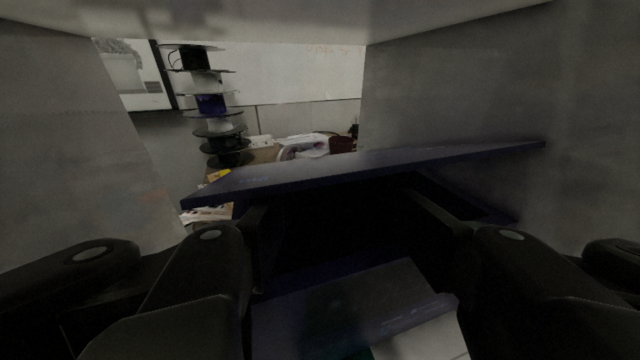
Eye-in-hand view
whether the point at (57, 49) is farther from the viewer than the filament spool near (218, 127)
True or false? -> false
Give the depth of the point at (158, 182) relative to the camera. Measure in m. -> about 0.242 meters
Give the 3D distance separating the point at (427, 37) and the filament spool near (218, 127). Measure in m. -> about 0.733 meters
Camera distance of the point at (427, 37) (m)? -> about 0.162 meters
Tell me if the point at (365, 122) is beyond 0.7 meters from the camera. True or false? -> false
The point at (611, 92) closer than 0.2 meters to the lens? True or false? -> true
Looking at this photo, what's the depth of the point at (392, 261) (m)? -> about 0.096 meters
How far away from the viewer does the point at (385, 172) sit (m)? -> about 0.078 meters
